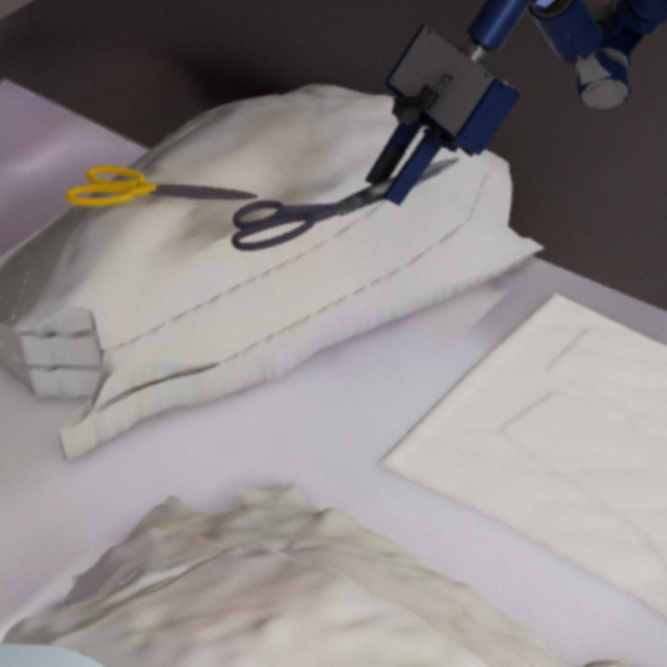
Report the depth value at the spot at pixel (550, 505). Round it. 1.7 meters
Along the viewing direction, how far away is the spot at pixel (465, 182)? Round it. 2.1 meters
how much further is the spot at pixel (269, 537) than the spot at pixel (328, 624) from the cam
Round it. 0.2 meters
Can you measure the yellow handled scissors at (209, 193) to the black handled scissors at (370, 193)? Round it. 0.2 meters
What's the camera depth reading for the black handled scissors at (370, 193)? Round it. 1.8 meters
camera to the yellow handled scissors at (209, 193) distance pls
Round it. 1.9 meters
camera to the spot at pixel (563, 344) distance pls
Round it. 1.9 meters
